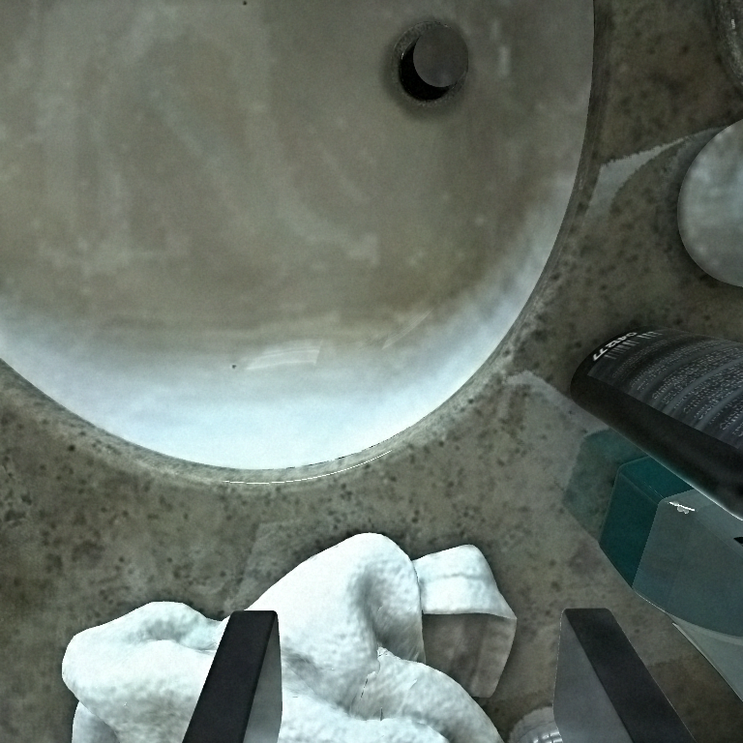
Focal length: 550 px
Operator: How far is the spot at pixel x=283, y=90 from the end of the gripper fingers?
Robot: 36.8 cm.
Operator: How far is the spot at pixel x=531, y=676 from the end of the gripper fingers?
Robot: 25.9 cm.
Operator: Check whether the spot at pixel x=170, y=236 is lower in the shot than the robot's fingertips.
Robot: No.
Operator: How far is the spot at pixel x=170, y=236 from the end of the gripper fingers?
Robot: 33.5 cm.
